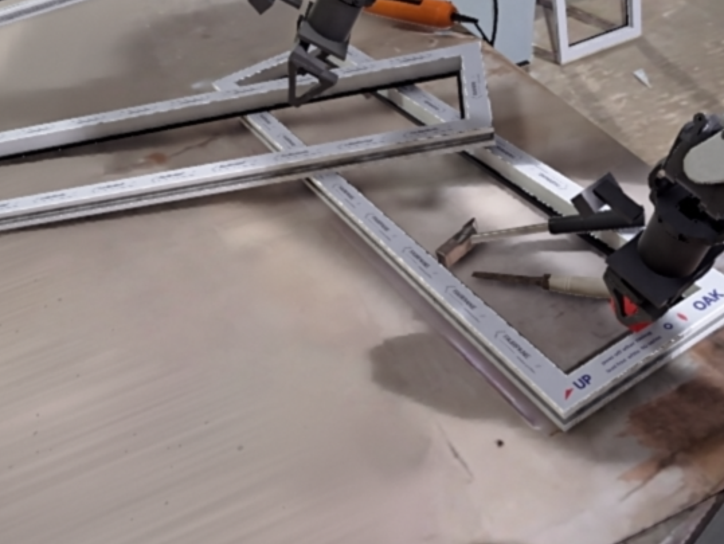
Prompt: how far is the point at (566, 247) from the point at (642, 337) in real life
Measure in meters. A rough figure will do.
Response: 0.20m.

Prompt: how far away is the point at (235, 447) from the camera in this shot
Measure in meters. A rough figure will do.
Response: 0.80m.

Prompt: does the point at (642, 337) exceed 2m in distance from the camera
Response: No.

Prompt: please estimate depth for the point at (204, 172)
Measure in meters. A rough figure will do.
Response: 1.13m.

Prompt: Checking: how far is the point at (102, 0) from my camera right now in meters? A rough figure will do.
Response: 1.99m.

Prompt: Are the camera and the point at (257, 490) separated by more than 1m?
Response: No.

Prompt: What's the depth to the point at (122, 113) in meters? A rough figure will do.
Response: 1.34m.

